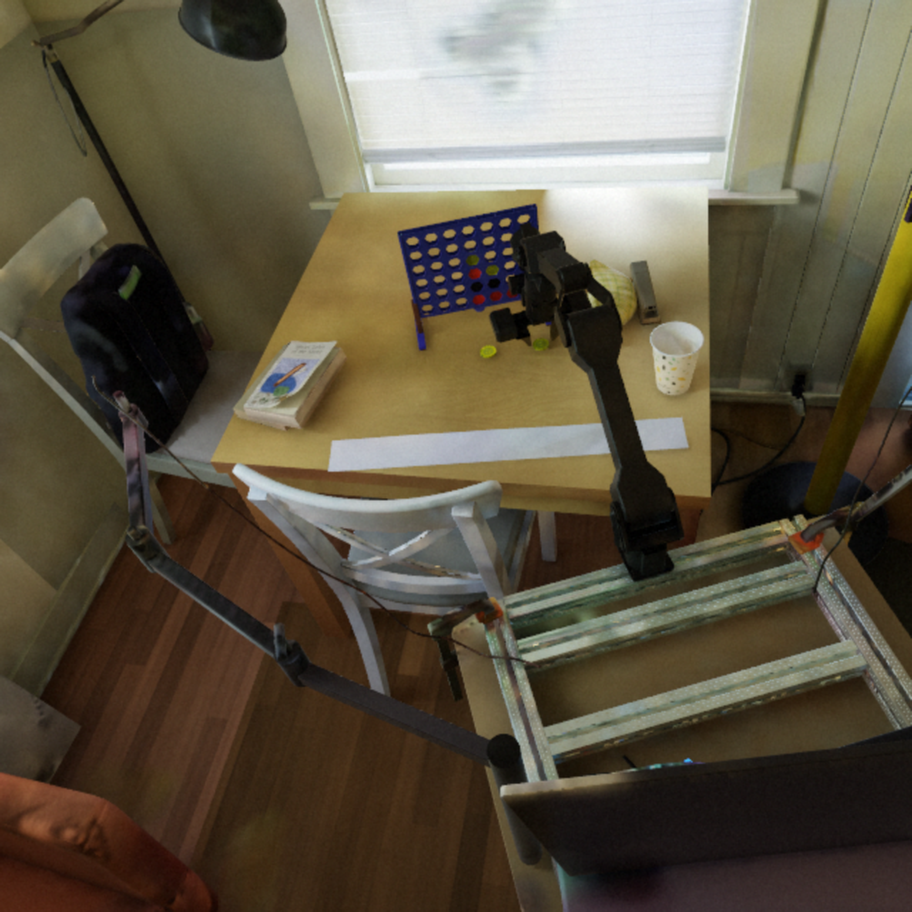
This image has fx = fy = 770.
front-most of the chair @ [29, 280], the grey stapler @ [649, 308] = The grey stapler
estimated depth of the blue board @ [465, 252] = 1.4 m
range the chair @ [29, 280] to the white speckled paper cup @ [677, 341] = 1.4 m
